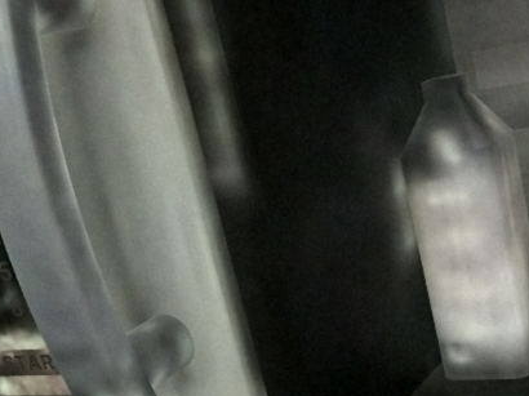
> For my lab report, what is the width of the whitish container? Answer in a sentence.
From the image, the width of the whitish container is estimated at 1.2 inches.
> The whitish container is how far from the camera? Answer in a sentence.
The camera sees the whitish container at a depth of 9.3 inches.
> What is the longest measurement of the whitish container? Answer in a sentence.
Based on the photo, the length of the whitish container is estimated at 3.1 inches.
